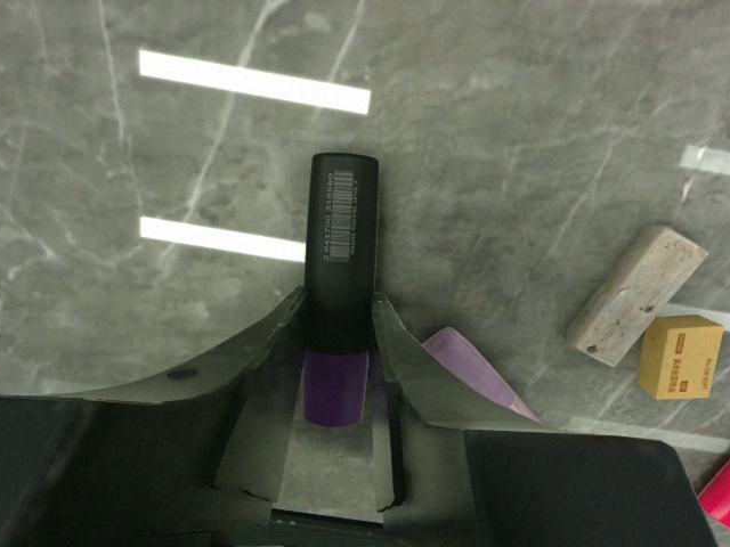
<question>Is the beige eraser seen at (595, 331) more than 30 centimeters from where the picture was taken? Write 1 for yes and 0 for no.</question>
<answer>0</answer>
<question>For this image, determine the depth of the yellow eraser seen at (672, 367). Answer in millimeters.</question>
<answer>144 millimeters.</answer>
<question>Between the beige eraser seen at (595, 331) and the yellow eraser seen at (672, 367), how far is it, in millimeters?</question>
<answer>36 millimeters.</answer>
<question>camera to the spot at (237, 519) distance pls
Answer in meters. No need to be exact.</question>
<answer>0.08 meters.</answer>
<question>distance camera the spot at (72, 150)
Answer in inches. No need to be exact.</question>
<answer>5 inches.</answer>
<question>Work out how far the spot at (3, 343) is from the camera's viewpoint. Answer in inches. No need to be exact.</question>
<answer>6 inches.</answer>
